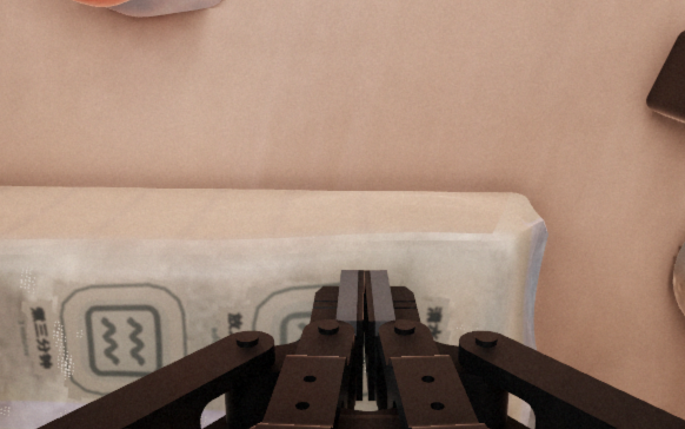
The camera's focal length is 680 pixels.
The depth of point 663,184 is 272 mm.
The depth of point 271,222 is 223 mm.
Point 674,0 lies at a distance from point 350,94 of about 127 mm.
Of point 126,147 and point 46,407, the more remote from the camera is point 126,147.
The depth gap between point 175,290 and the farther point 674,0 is 48 mm.
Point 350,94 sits 264 mm from the camera.
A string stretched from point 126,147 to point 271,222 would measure 85 mm.
